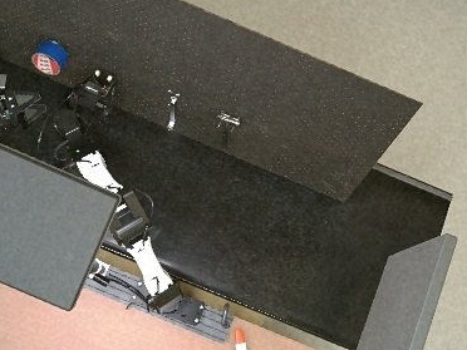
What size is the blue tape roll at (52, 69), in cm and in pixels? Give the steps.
True span ≈ 8.1 cm
Edge pixels: (36, 49), (62, 66)
Span in the image = √((62 - 36)² + (66 - 49)²) = 31 px
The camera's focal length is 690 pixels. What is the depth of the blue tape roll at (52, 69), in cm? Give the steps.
Depth = focal length · true span / span in the image = 690 · 8.1 / 31 = 180.3 cm
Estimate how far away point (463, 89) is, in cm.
313.8
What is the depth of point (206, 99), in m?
1.887
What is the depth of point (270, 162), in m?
2.058
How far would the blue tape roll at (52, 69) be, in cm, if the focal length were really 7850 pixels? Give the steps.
Depth = focal length · true span / span in the image = 7850 · 8.1 / 31 = 2051.1 cm
